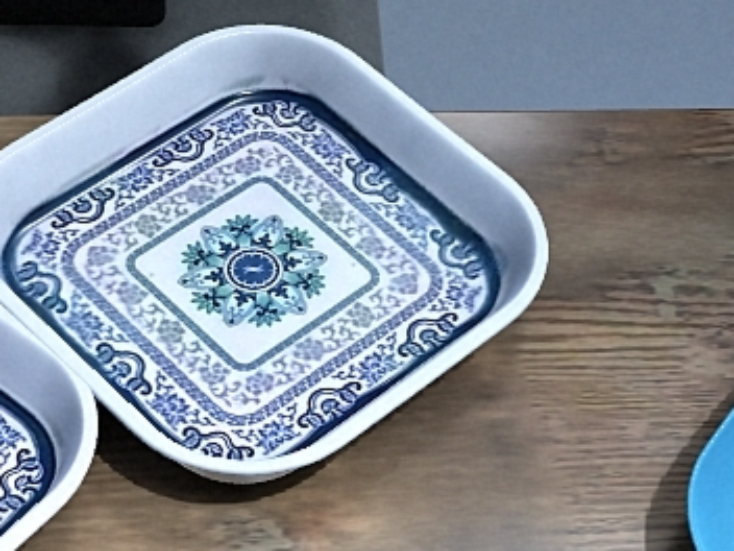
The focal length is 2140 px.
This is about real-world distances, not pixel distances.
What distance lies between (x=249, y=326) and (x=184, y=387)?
0.098ft

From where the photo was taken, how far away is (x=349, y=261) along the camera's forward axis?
67.0 centimetres

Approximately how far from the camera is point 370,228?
2.228 feet

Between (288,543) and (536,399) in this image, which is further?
(536,399)

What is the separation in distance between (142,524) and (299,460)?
50 millimetres

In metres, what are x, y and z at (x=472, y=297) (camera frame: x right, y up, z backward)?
(0.033, -0.007, -0.665)

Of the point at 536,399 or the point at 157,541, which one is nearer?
the point at 157,541

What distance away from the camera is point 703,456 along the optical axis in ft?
1.993

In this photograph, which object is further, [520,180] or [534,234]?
[520,180]

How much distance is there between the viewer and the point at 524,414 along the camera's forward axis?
2.115 feet

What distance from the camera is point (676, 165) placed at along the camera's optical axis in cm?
71.6

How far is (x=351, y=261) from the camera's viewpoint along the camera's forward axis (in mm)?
670

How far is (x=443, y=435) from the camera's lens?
0.637 meters

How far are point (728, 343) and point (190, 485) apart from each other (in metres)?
0.176

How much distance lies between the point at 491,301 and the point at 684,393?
0.066 m

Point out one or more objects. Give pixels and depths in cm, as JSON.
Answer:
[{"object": "blue white patterned plate", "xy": [209, 297], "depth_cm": 65.6}]

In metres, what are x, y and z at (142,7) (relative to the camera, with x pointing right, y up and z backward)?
(-0.156, 0.186, -1.495)

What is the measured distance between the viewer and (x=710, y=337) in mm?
669
